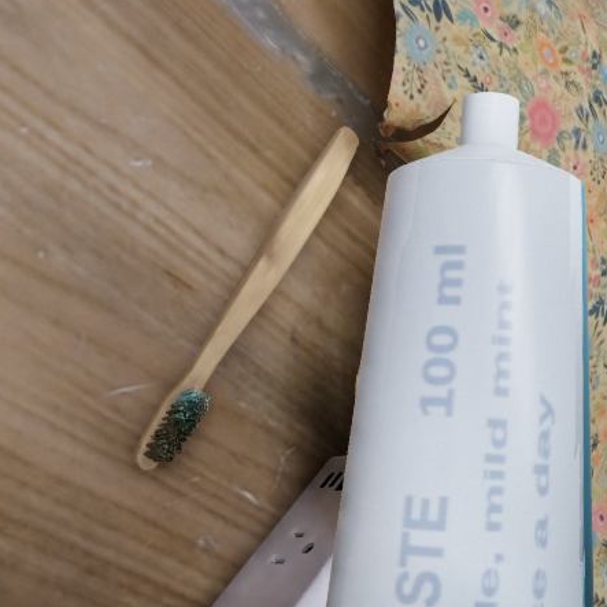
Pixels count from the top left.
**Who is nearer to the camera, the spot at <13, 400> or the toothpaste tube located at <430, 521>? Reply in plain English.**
Out of the spot at <13, 400> and the toothpaste tube located at <430, 521>, closest to the camera is the toothpaste tube located at <430, 521>.

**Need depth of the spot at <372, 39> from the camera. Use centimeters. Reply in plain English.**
From where the picture was taken, the spot at <372, 39> is about 43.2 cm away.

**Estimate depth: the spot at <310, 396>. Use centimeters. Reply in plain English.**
The range from the camera to the spot at <310, 396> is 36.2 cm.

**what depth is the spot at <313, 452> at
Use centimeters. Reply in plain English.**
The estimated depth of the spot at <313, 452> from the camera is 35.7 cm.

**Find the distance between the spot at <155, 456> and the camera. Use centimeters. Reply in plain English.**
In camera coordinates, the spot at <155, 456> has a depth of 30.1 cm.

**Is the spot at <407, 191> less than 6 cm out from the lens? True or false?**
false

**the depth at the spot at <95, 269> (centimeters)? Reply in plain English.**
The camera sees the spot at <95, 269> at a depth of 31.6 cm.

